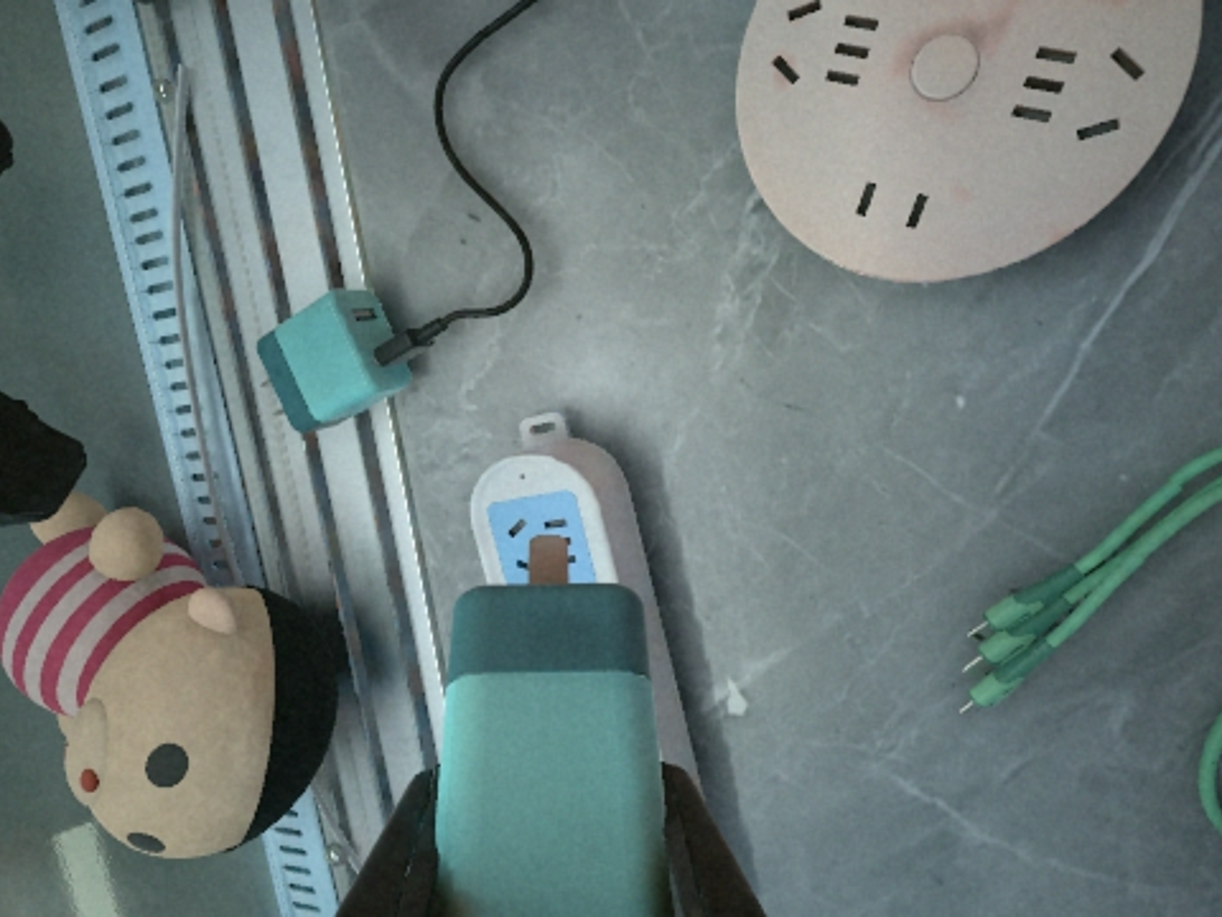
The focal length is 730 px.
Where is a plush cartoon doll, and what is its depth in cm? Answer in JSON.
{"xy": [225, 699], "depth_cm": 26.5}
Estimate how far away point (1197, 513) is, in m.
0.19
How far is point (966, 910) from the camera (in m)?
0.25
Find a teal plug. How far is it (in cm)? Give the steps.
Position in the image: (518, 790)
Opposite edges: (443, 725), (656, 725)
Span in the image = 656 − 443 = 213 px
Physical span ≈ 2.5 cm
Depth = focal length × physical span ÷ span in the image = 730 × 2.5 ÷ 213 = 8.6 cm
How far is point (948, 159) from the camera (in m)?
0.18
